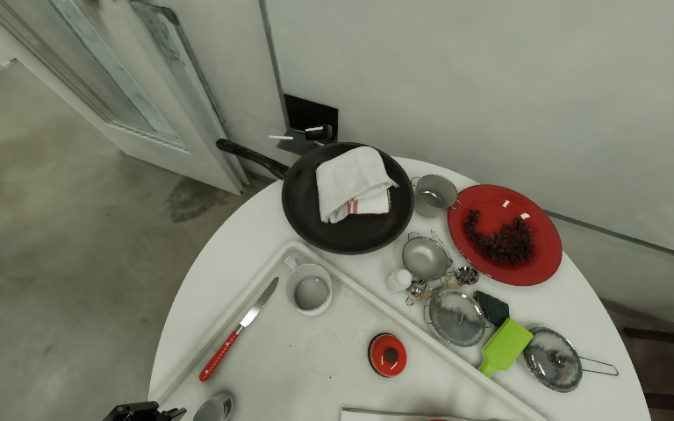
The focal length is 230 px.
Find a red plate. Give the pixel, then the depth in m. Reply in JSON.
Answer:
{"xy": [493, 217], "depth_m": 0.573}

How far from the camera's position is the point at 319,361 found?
1.378ft

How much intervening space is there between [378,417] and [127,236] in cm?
156.7

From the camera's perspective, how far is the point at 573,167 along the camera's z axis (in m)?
0.621

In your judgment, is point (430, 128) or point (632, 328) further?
point (632, 328)

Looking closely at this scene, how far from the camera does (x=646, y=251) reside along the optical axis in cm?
77.2

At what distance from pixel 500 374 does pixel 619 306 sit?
4.158ft

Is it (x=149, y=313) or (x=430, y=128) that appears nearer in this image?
(x=430, y=128)

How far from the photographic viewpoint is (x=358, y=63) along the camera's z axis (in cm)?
60.9

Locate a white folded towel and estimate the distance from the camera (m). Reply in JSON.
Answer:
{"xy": [364, 189], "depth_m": 0.481}

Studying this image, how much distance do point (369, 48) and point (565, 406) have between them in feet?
2.741

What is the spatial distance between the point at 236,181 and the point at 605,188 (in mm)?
1508

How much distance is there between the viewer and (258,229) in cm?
54.8

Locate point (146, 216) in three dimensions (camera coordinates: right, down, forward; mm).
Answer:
(-1132, 34, 1353)

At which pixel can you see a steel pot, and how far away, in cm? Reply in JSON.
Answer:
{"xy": [428, 320], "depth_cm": 44.6}

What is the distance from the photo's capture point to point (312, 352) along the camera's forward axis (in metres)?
0.427

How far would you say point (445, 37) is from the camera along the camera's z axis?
494mm

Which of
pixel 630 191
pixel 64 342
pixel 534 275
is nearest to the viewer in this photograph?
pixel 534 275

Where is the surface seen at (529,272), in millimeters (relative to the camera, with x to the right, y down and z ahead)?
(421, 135, 496)

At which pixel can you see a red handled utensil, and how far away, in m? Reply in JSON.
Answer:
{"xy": [204, 376], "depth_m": 0.396}

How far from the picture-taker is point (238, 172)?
4.555 ft
